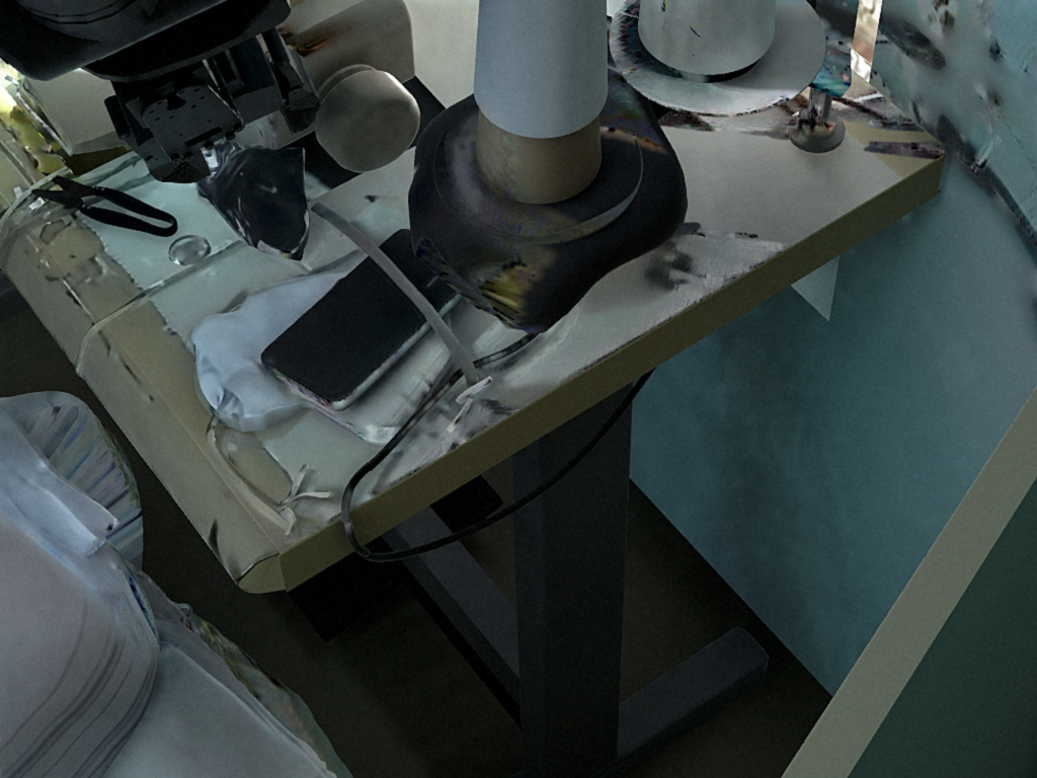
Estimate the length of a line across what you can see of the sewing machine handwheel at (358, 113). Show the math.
Real size ~ 6.6 cm
Opposite edges: (326, 80), (400, 155)
Size in pixels = sqrt((400 - 326)**2 + (155 - 80)**2) = 105 px
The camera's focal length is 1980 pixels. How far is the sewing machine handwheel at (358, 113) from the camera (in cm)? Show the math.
Distance from the camera = focal length * real size / size in pixels = 1980 * 6.6 / 105 = 124.5 cm
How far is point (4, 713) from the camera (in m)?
1.029
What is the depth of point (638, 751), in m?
1.810
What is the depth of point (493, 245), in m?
1.064
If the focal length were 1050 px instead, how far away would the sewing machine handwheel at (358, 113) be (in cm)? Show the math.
Distance from the camera = focal length * real size / size in pixels = 1050 * 6.6 / 105 = 66.0 cm
